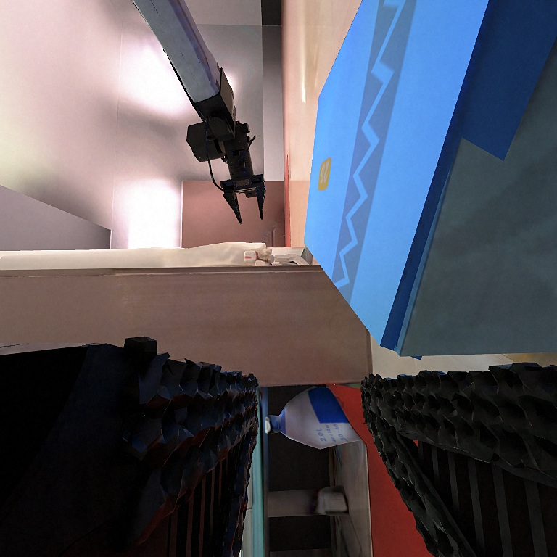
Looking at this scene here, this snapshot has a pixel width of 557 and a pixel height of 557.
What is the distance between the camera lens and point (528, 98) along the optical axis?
7.2 centimetres

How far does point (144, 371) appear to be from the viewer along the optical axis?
1.6 cm

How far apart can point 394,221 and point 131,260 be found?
959 mm

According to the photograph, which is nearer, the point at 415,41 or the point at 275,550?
the point at 415,41

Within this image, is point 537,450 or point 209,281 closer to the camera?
point 537,450

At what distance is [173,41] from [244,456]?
0.471 metres

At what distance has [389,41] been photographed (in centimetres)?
11.6

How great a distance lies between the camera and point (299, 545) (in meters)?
1.003

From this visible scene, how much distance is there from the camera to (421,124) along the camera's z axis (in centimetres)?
8.8

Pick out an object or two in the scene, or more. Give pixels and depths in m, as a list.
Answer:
- light blue shoebox lid [365,177]: 0.139 m

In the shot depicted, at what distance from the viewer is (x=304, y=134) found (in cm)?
157.7

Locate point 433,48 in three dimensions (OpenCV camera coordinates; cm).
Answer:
(6.4, -9.4, 8.3)

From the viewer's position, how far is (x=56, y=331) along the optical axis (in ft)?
1.814

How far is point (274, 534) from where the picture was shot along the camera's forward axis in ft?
3.295

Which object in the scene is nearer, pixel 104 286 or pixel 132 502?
pixel 132 502

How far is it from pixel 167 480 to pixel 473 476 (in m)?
0.055

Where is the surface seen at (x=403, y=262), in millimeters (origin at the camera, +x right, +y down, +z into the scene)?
(60, -8, 96)

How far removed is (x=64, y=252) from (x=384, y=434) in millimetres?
1204
